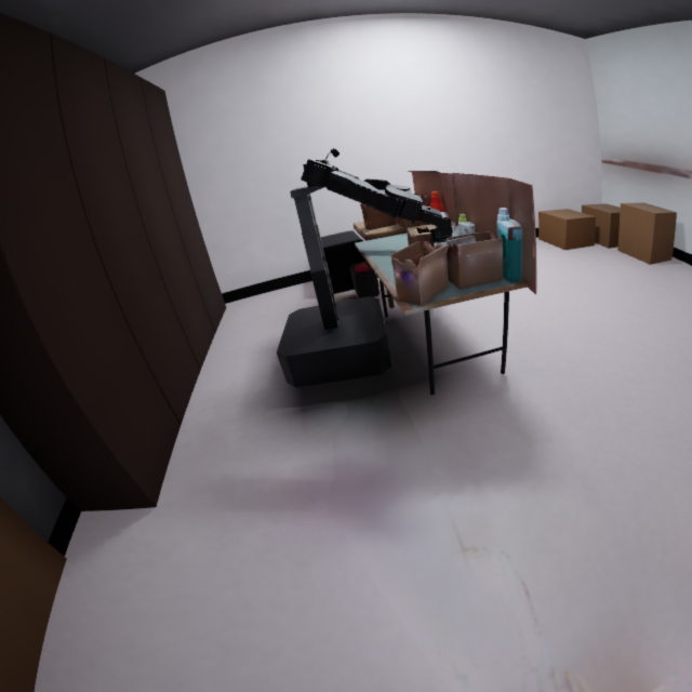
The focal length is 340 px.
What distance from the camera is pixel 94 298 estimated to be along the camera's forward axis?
122.7cm

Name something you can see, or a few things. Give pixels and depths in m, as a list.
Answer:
- teal detergent bottle (509, 236): 1.228 m

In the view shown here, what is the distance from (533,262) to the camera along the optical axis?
3.979 feet

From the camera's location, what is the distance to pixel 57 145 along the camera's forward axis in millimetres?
943

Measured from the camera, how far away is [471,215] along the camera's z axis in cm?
170.1

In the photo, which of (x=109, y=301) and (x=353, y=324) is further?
(x=353, y=324)

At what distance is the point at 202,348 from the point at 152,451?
1.16 meters

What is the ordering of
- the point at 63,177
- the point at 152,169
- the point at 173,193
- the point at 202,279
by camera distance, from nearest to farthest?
the point at 63,177 < the point at 152,169 < the point at 173,193 < the point at 202,279

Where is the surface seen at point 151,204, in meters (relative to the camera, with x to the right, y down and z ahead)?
(-1.313, -0.955, 1.939)

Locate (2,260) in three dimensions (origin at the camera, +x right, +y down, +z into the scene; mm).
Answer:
(-1123, -281, 698)

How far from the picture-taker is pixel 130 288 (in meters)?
1.56

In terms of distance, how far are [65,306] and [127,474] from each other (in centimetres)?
73.5

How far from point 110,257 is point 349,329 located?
1.34 m

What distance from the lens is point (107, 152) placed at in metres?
1.37

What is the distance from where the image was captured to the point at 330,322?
195.1cm

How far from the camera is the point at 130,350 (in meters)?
1.46

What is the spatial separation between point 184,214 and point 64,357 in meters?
1.99

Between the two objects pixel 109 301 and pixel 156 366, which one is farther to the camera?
pixel 156 366
